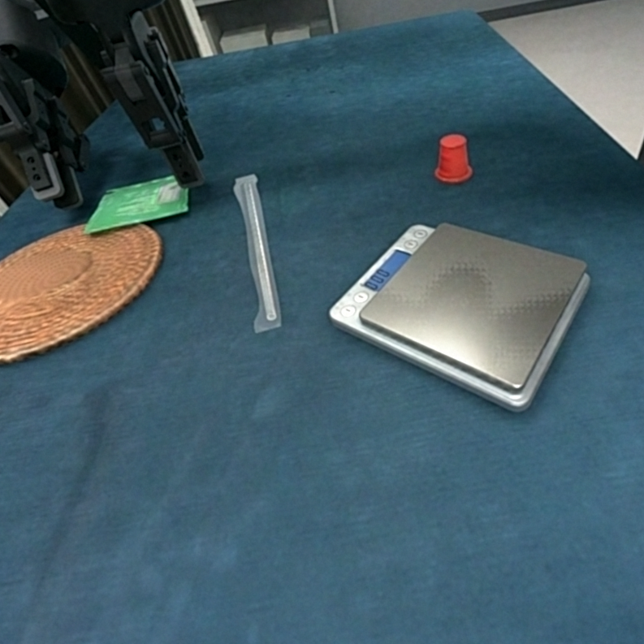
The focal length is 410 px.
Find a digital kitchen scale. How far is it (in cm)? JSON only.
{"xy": [457, 329], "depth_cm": 21.6}
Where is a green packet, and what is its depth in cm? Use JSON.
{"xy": [120, 209], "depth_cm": 37.3}
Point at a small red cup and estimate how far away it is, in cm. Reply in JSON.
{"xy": [452, 154], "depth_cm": 33.6}
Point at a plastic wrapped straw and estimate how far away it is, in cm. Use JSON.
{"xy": [263, 284], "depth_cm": 28.1}
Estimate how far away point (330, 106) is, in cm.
50.9
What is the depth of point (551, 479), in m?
0.176
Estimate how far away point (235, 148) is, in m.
0.461
